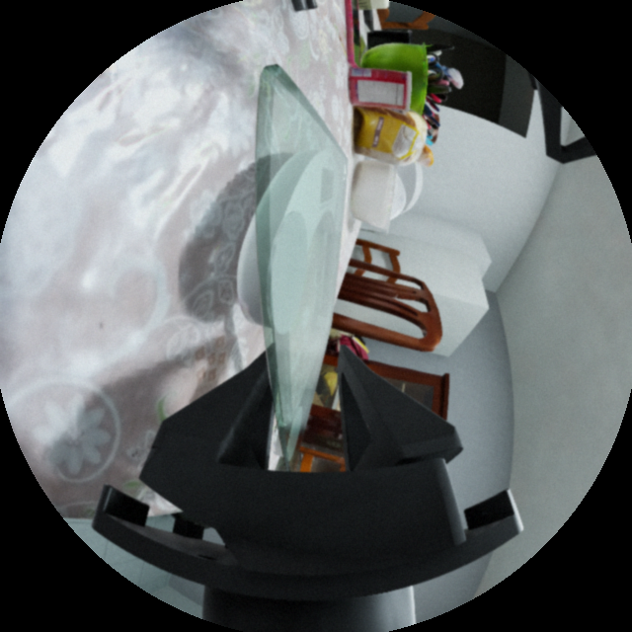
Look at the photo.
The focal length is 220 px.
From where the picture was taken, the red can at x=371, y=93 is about 0.213 m away.
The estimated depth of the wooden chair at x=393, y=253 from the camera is 1.527 m.
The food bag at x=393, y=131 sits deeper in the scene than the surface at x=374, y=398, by 0.209 m.
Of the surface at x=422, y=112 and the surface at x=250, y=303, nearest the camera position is the surface at x=250, y=303.
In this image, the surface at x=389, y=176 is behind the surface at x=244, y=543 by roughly 0.331 m.
